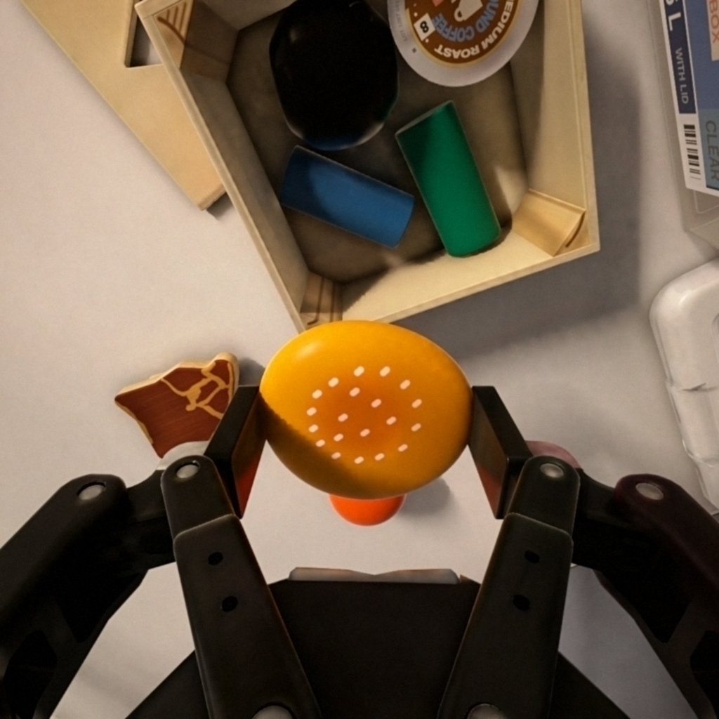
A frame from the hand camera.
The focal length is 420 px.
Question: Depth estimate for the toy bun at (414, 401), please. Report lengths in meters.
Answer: Approximately 0.124 m

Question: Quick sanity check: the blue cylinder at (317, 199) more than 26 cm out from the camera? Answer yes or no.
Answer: No

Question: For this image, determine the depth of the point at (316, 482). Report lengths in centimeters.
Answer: Approximately 14.1 cm

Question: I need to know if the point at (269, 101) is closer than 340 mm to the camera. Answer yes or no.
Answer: Yes

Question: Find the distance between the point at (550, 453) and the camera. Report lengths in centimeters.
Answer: Approximately 10.9 cm

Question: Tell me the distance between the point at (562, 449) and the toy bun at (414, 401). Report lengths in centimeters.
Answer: Approximately 4.1 cm

